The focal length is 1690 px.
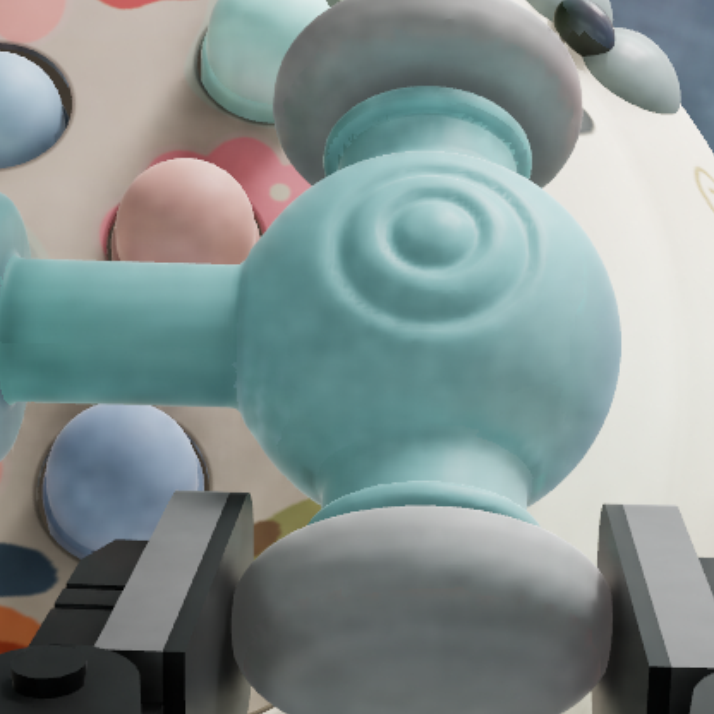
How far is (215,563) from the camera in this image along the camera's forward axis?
0.454ft

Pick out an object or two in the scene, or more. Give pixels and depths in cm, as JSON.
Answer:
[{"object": "toy hammer", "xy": [424, 131], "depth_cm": 17.1}]

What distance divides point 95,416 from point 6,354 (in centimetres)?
6.8

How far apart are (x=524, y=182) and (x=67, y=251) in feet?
0.358

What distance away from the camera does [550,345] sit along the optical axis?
0.152 meters

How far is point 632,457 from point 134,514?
7.5cm

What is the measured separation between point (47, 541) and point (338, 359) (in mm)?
95

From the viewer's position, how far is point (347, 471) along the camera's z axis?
15.2 centimetres

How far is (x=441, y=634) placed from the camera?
0.138 metres

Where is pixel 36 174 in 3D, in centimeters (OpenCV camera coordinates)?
(-4.9, -2.8, 25.9)

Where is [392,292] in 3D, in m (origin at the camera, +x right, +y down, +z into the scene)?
(0.003, -0.006, 0.150)

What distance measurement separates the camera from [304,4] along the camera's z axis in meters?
0.258

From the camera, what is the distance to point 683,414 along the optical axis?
266 mm

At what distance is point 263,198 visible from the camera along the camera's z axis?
0.854 ft

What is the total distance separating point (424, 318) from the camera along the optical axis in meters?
0.150
